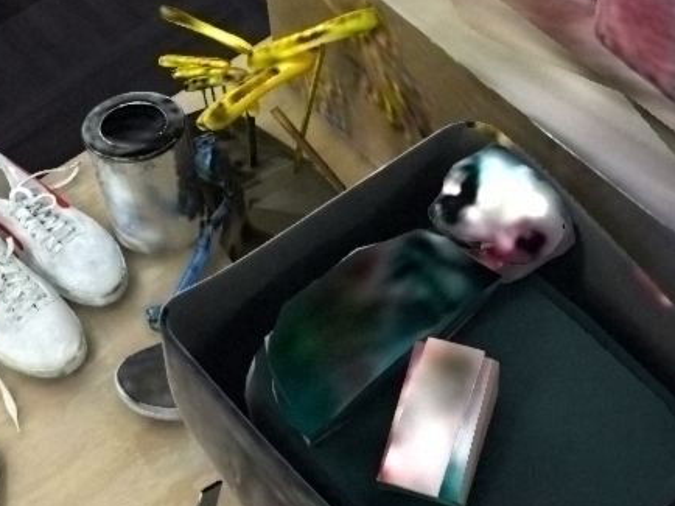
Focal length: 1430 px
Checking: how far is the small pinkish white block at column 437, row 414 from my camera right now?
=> Approximately 3.2 feet.
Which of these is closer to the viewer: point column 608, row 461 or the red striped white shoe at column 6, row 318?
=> Point column 608, row 461.
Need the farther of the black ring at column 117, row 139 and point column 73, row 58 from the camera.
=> Point column 73, row 58.
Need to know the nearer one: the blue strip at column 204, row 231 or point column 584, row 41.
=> Point column 584, row 41.
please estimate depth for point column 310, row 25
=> Approximately 4.8 feet.
